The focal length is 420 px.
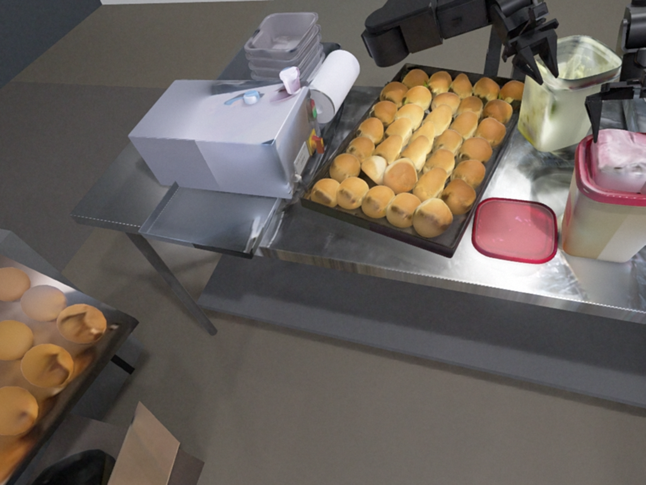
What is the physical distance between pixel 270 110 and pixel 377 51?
0.300m

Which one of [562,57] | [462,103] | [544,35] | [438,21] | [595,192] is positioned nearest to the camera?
[595,192]

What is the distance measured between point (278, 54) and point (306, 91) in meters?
0.128

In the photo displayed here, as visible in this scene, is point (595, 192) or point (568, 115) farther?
point (568, 115)

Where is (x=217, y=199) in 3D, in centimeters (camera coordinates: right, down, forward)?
(-28.8, -11.8, 116.0)

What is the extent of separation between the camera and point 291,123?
3.391 feet

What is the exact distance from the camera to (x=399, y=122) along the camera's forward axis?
3.822 feet

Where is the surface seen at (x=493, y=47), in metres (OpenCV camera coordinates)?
(0.566, -0.648, 1.410)

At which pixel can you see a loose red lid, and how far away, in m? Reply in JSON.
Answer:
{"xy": [517, 227], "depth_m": 0.969}

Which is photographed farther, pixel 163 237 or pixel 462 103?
pixel 462 103

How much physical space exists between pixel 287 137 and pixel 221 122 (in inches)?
6.83

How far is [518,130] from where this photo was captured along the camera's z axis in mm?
1161

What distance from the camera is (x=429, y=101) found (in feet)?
4.108

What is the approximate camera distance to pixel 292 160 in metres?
1.065

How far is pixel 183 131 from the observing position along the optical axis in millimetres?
1057

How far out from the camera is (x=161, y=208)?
1152 mm

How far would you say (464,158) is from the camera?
108.8cm

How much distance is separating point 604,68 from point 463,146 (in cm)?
35.4
